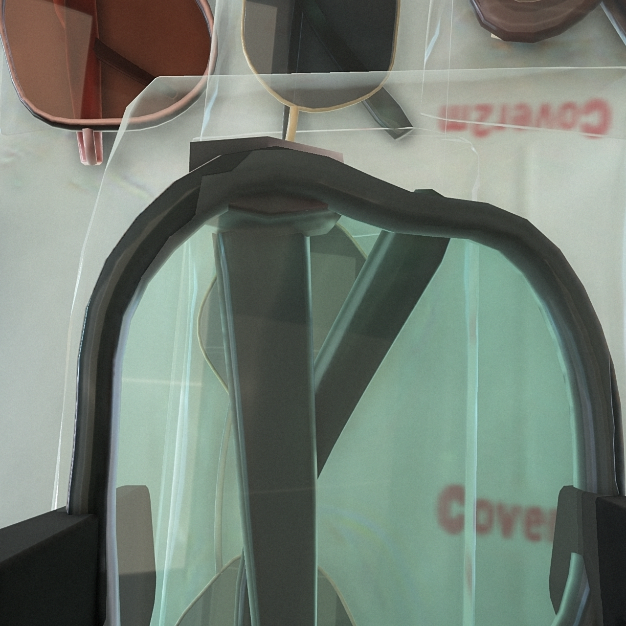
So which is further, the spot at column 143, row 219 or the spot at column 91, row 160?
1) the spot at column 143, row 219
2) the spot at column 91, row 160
2)
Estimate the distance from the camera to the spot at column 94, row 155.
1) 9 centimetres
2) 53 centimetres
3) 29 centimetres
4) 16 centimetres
4)
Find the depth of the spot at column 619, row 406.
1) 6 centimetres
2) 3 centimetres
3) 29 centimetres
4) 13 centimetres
1)
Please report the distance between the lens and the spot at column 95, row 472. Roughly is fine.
5 centimetres.
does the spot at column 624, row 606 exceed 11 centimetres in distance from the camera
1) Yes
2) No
2)
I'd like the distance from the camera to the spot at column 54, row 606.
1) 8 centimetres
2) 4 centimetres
2)
